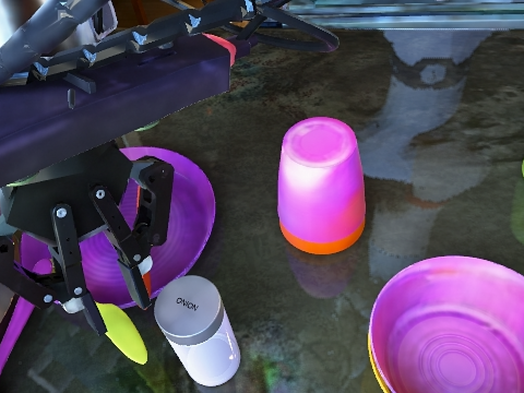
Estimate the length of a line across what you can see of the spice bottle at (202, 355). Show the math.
True size: about 4.1 cm
Endpoints: (184, 366), (235, 339)
Apparent size = sqrt((235 - 184)^2 + (366 - 339)^2) = 58 px
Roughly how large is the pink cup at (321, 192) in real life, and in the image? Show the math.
True size: about 10.4 cm
Endpoints: (321, 117), (321, 243)
Apparent size = 243 - 117 = 126 px
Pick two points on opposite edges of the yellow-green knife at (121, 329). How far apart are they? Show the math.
True size: about 2.0 cm
Endpoints: (109, 338), (132, 323)
Apparent size = sqrt((132 - 109)^2 + (338 - 323)^2) = 27 px
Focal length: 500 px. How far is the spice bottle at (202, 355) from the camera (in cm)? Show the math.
Distance from the camera = focal length * true size / apparent size = 500 * 4.1 / 58 = 35.3 cm
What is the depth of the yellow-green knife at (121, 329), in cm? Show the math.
Distance from the camera = focal length * true size / apparent size = 500 * 2.0 / 27 = 37.0 cm
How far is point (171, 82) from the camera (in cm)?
22.5
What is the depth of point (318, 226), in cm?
40.1
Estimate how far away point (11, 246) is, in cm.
29.0
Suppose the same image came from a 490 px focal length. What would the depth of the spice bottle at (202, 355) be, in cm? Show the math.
Distance from the camera = focal length * true size / apparent size = 490 * 4.1 / 58 = 34.6 cm
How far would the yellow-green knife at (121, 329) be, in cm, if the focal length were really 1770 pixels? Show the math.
Distance from the camera = focal length * true size / apparent size = 1770 * 2.0 / 27 = 131.1 cm
